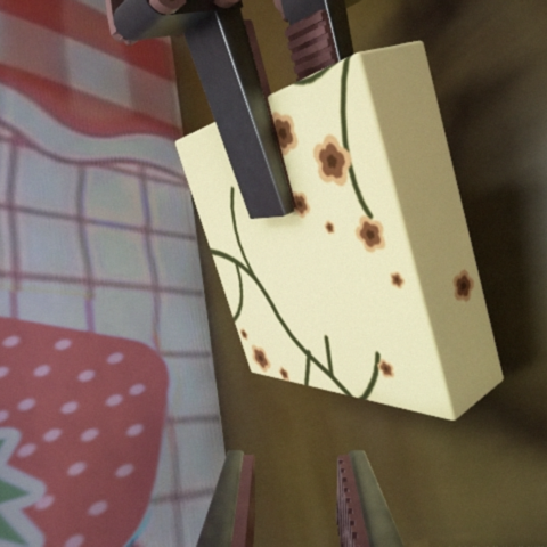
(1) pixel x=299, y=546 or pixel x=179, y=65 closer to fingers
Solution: Pixel x=299, y=546.
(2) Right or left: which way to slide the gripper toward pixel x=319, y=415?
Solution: Right.
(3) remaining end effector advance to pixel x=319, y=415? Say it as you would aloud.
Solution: One hundred seventeen millimetres.
